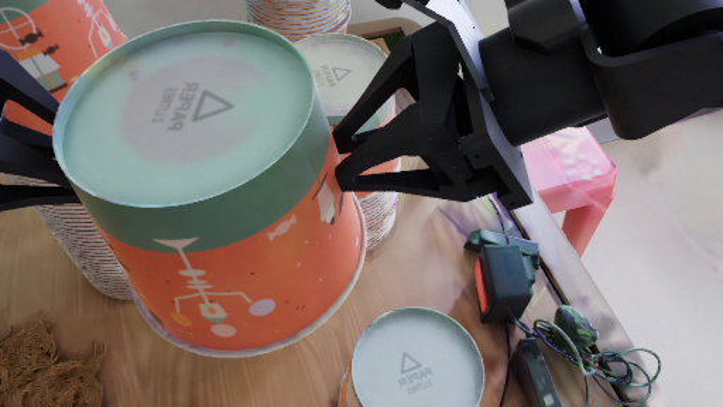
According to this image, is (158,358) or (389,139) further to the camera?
(158,358)

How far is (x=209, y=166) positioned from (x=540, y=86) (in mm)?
155

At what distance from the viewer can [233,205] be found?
0.783 ft

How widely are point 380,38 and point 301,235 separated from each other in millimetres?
821

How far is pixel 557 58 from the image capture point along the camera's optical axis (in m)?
0.23

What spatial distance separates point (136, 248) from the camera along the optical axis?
0.26m

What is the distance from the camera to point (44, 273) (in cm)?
72.4

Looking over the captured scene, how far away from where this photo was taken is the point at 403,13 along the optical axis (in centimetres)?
115.2

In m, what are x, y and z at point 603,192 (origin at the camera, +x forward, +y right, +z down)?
(1.108, 0.497, -0.022)

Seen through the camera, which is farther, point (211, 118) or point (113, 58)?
point (113, 58)

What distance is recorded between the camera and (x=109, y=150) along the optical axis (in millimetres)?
260

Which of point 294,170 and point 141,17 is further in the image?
point 141,17

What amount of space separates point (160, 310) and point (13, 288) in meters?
0.53

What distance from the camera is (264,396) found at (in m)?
0.64

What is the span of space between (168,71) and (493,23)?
3.629 feet

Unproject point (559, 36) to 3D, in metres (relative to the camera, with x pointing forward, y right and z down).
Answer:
(0.228, 0.084, -0.071)

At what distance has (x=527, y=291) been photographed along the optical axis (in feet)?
2.13
